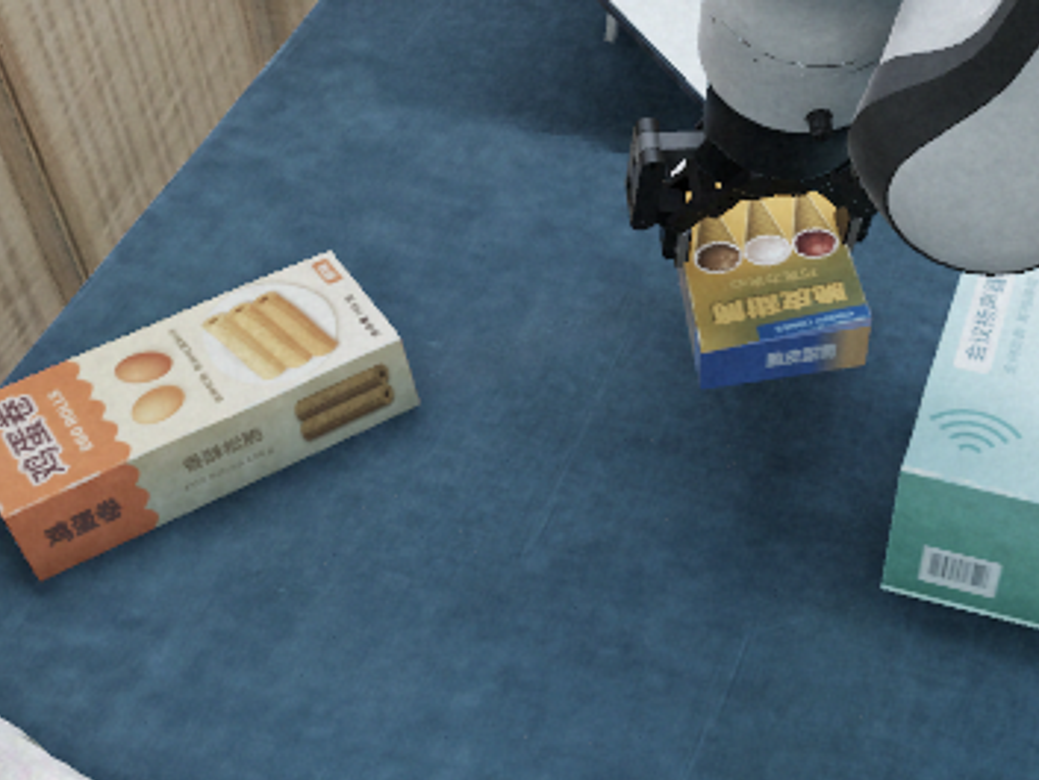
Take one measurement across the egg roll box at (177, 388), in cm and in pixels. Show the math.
Actual size ≈ 10.0 cm
Edge pixels: (149, 327), (227, 494)
Size in pixels = √((227 − 149)² + (494 − 327)²) = 184 px
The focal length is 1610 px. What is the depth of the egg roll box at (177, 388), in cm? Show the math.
Depth = focal length × actual size ÷ size in pixels = 1610 × 10.0 ÷ 184 = 87.5 cm
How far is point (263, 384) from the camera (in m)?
0.845
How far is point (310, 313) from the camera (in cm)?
87.7
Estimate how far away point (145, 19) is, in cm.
165.8
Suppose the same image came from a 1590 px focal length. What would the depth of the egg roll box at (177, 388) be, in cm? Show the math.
Depth = focal length × actual size ÷ size in pixels = 1590 × 10.0 ÷ 184 = 86.4 cm
